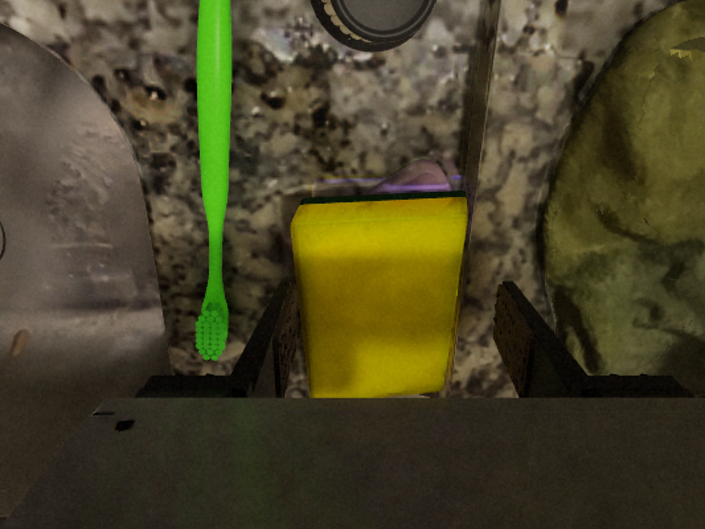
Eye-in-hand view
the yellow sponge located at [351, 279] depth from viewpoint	9 inches.
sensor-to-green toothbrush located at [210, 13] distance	8 inches.
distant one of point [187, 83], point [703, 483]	Point [187, 83].
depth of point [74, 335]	19 inches.
